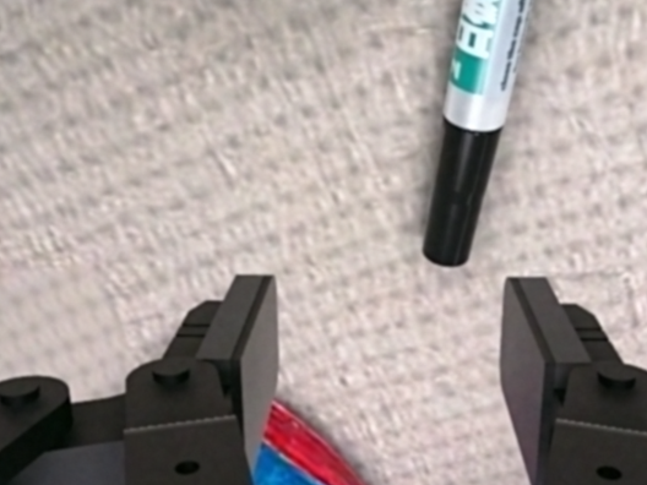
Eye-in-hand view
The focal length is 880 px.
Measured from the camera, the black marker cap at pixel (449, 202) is 24cm away.
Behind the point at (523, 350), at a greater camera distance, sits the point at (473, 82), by 8cm.
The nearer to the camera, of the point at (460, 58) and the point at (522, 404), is the point at (522, 404).
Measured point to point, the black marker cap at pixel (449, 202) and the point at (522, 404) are 11cm apart.
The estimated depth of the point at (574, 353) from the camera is 12cm.
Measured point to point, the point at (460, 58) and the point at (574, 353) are 11cm apart.
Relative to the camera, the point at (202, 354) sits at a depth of 13cm.
